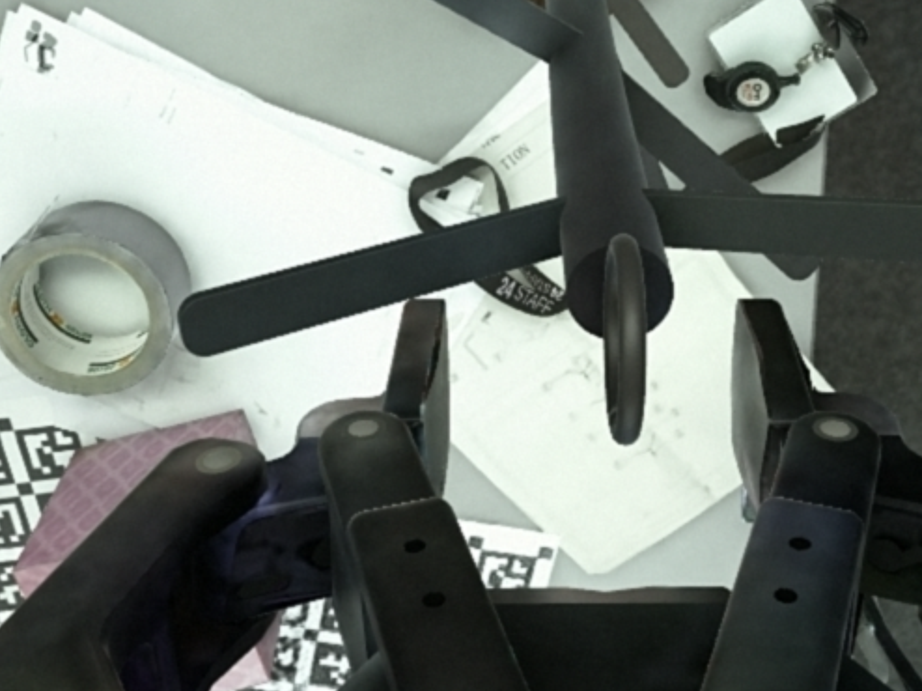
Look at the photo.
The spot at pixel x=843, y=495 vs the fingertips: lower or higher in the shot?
lower
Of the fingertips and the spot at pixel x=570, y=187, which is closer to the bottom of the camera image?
the fingertips
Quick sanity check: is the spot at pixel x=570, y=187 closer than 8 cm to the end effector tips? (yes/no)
yes
